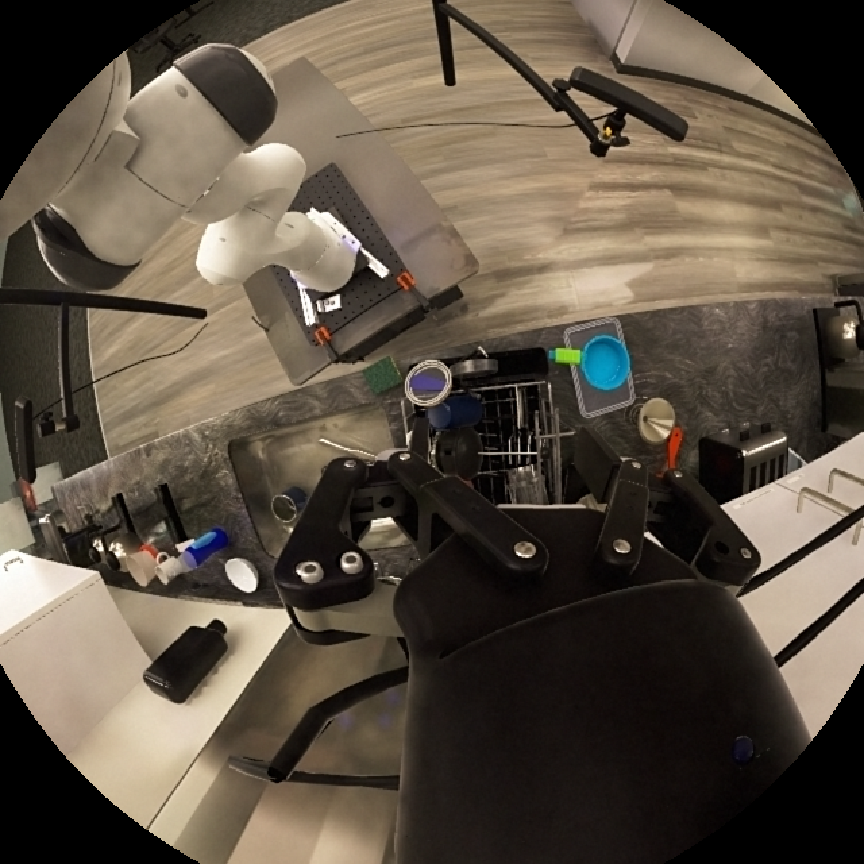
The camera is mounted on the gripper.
[request] how far is the spot at (174, 209) off the gripper centerline, left or right?
[reply] 22.0 centimetres left, roughly.
[request] To point the jaws dead-on at the spot at (548, 436), how much should they move horizontally and vertically in the end effector's frame?
[reply] The move is 11.3 centimetres right and 12.0 centimetres down.
[request] As viewed from the wrist camera, by how much is the spot at (751, 513) above or below the gripper's line?
[reply] The spot at (751, 513) is 12.9 centimetres down.
